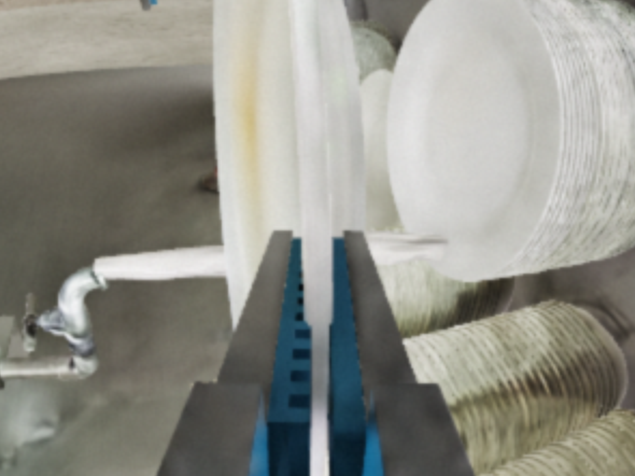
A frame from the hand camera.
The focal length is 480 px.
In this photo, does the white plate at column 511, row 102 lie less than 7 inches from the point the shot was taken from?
No.

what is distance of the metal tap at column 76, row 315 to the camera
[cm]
34.6 centimeters.

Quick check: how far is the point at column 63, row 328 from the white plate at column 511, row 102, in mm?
393 millimeters.

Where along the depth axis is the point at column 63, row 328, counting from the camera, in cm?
34.8 centimeters.

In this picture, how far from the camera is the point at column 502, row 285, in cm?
47.8 centimeters.

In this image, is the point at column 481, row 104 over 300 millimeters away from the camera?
Yes.

